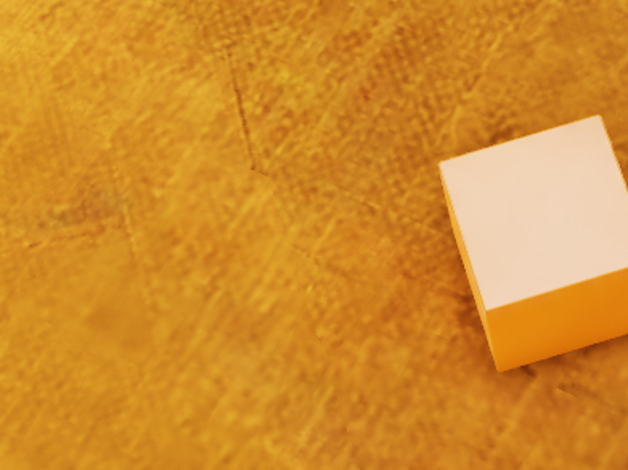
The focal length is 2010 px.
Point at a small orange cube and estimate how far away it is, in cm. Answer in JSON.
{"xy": [537, 251], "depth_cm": 28.9}
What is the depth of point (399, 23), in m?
0.337
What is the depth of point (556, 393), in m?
0.309
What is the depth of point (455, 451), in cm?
30.7
